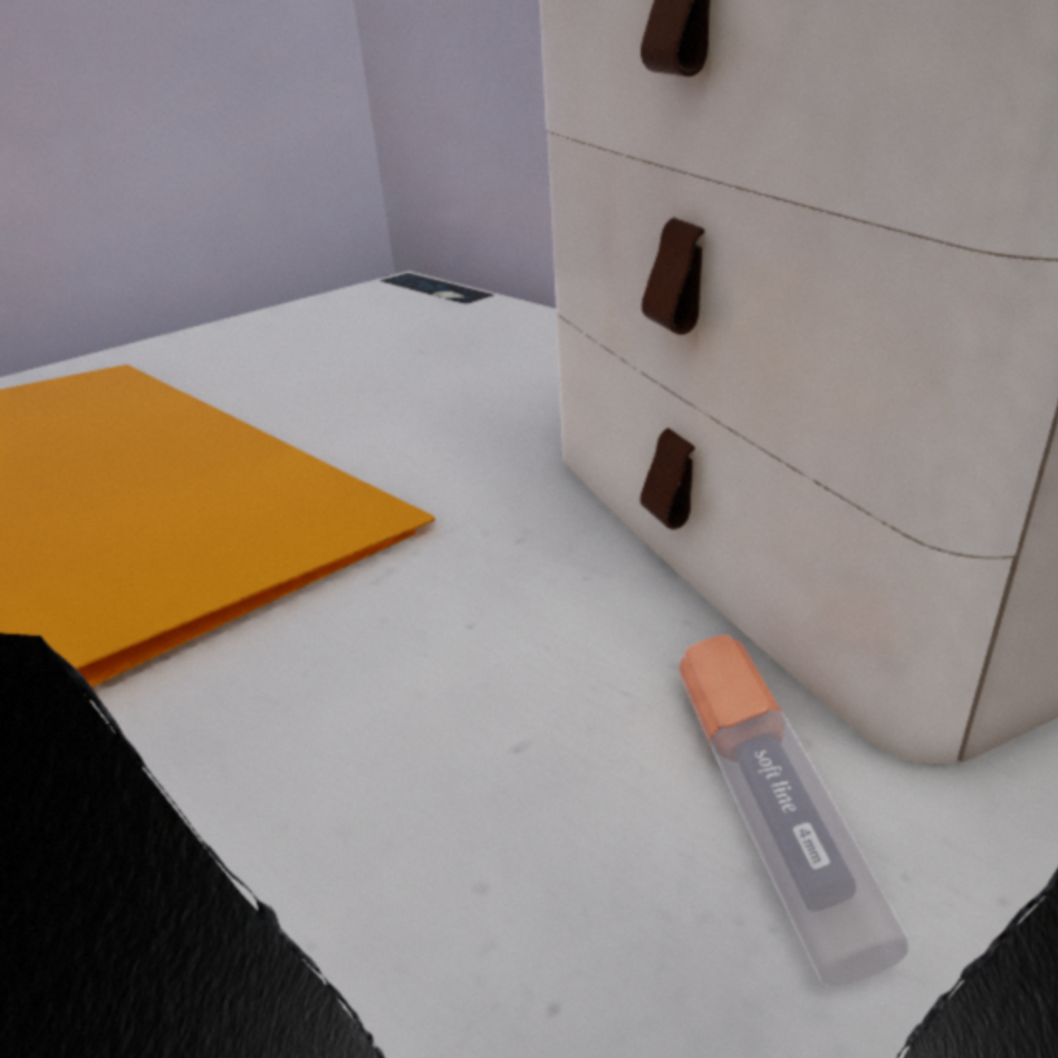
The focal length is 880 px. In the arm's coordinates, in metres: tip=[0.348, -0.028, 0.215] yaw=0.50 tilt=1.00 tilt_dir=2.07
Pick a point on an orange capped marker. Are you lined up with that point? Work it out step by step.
Orange capped marker: pixel (767, 770)
Spot straight below the gripper: below the image
Error right in the image ≈ 0.039 m
Error up in the image ≈ 0.134 m
Image right, in the arm's axes = (cos(yaw), sin(yaw)) = (cos(0.50), sin(0.50)) = (0.878, 0.479)
Image up, in the arm's axes = (-sin(yaw), cos(yaw)) = (-0.479, 0.878)
Move = error right * image right + error up * image up = 0.039 * (0.878, 0.479) + 0.134 * (-0.479, 0.878) = (-0.030, 0.136) m
New position = tip + move = (0.348, -0.028) + (-0.030, 0.136) = (0.318, 0.108) m
Distance to move = sqrt((-0.030)^2 + 0.136^2) = 0.139 m
Lined up (within 0.02 m)? 0.139 >= 0.02, so no
